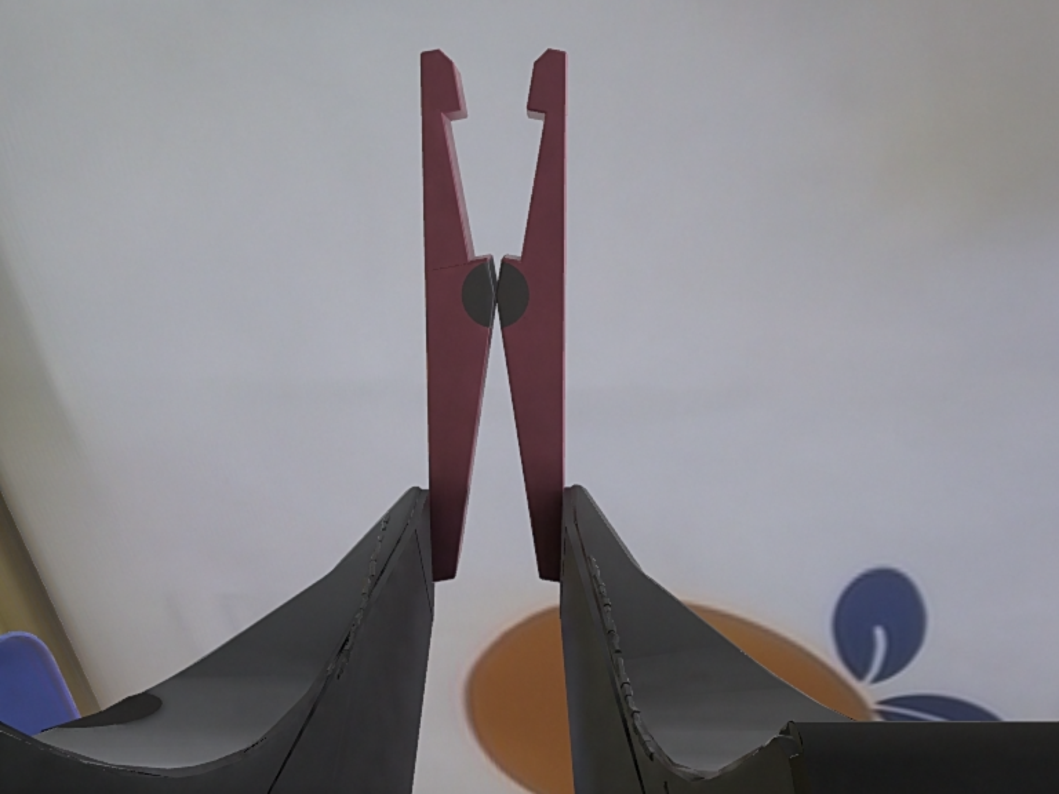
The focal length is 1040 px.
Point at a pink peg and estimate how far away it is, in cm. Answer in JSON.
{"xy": [458, 287], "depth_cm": 13.7}
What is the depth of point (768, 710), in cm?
7.4
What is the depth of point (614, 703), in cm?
8.1
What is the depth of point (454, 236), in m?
0.136
